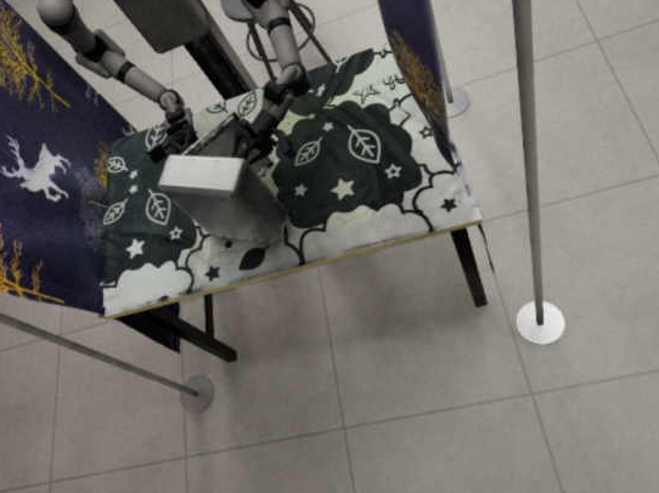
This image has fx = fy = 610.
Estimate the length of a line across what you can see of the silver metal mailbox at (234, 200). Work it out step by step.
Real size ≈ 30.7 cm
Endpoints: (192, 144), (265, 241)
Apparent size = √((265 - 192)² + (241 - 144)²) = 121 px
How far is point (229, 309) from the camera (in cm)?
239.7
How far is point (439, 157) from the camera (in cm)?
149.0
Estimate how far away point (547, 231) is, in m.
2.049
